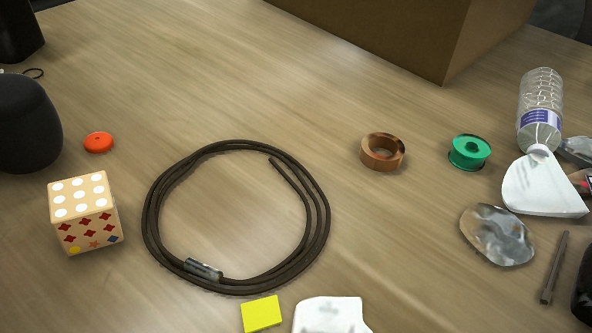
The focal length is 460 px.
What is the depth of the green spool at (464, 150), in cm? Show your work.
Actual span ≈ 4.1 cm
Edge pixels: (453, 146), (484, 158)
Span in pixels = sqrt((484 - 453)^2 + (158 - 146)^2) = 33 px
Depth = focal length * actual span / span in pixels = 460 * 4.1 / 33 = 57.2 cm
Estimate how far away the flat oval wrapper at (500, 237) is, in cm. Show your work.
Actual span ≈ 8.6 cm
Edge pixels: (468, 207), (526, 262)
Span in pixels = sqrt((526 - 468)^2 + (262 - 207)^2) = 80 px
Depth = focal length * actual span / span in pixels = 460 * 8.6 / 80 = 49.5 cm
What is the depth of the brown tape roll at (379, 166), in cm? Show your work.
Actual span ≈ 5.5 cm
Edge pixels: (360, 146), (402, 157)
Span in pixels = sqrt((402 - 360)^2 + (157 - 146)^2) = 43 px
Depth = focal length * actual span / span in pixels = 460 * 5.5 / 43 = 58.8 cm
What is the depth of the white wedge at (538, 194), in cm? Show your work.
Actual span ≈ 8.0 cm
Edge pixels: (516, 159), (552, 216)
Span in pixels = sqrt((552 - 516)^2 + (216 - 159)^2) = 67 px
Depth = focal length * actual span / span in pixels = 460 * 8.0 / 67 = 54.9 cm
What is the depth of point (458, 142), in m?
0.606
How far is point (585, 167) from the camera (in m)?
0.616
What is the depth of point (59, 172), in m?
0.559
